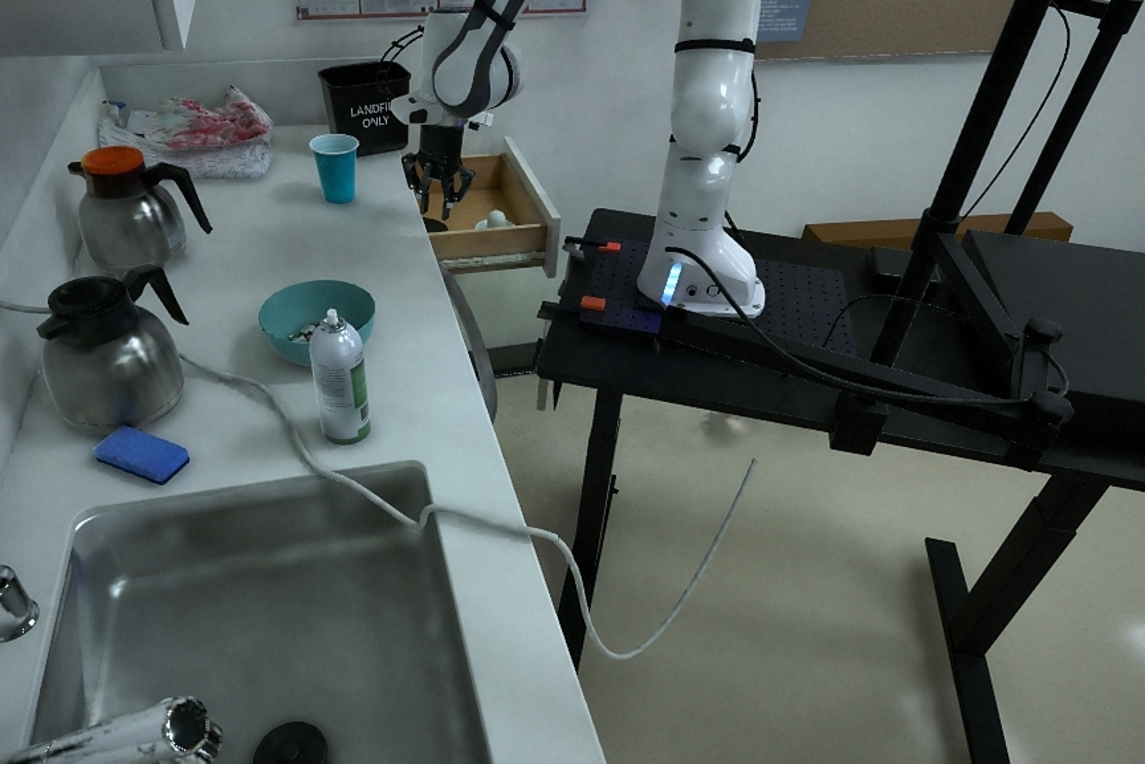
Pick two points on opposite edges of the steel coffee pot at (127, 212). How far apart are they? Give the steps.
True size ≈ 19.5 cm
Edges: (78, 222), (198, 199)
Size in pixels = sqrt((198 - 78)^2 + (222 - 199)^2) = 122 px
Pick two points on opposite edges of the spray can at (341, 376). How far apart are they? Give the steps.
True size ≈ 6.5 cm
Edges: (314, 381), (365, 373)
Size in pixels = sqrt((365 - 314)^2 + (381 - 373)^2) = 52 px
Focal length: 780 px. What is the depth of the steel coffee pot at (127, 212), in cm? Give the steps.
Depth = focal length * true size / size in pixels = 780 * 19.5 / 122 = 124.7 cm
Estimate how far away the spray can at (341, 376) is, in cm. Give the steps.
Depth = focal length * true size / size in pixels = 780 * 6.5 / 52 = 97.5 cm
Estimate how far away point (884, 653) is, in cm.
182.9
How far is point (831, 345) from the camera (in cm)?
129.2
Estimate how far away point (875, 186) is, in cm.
248.1
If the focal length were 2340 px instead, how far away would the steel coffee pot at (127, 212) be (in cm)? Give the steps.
Depth = focal length * true size / size in pixels = 2340 * 19.5 / 122 = 374.0 cm
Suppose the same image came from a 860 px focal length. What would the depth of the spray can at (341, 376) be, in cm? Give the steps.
Depth = focal length * true size / size in pixels = 860 * 6.5 / 52 = 107.5 cm
